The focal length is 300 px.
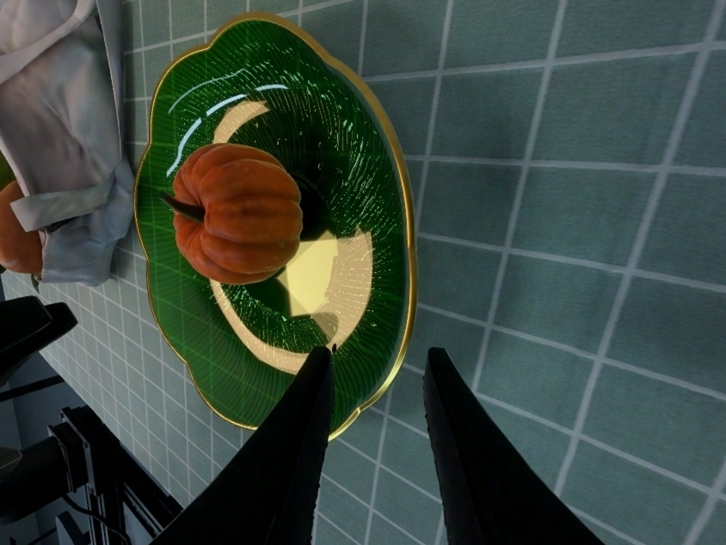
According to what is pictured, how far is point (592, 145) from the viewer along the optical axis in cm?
11.7

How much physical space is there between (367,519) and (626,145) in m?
0.268

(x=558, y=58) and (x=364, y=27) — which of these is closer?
(x=558, y=58)

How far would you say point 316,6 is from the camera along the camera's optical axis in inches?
7.09

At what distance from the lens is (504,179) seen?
0.137 m

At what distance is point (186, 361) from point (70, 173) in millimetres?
232

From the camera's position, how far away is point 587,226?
121 millimetres

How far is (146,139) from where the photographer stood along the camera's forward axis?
0.307m

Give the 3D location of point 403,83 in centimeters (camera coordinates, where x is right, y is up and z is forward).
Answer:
(2.3, 9.8, 15.8)

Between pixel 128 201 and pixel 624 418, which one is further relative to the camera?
pixel 128 201

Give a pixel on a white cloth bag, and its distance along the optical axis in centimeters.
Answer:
(74,128), 31.2 centimeters

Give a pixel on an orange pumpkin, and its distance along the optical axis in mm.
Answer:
[220, 217], 161 mm

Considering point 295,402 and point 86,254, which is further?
point 86,254

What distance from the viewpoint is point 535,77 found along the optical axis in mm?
125

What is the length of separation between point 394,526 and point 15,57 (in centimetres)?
49.8

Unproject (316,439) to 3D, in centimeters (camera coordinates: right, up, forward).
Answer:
(-1.2, -4.5, 8.3)

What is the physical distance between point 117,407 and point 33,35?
449mm

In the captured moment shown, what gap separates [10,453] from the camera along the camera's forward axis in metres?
0.269

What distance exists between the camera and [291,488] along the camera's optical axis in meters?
0.061
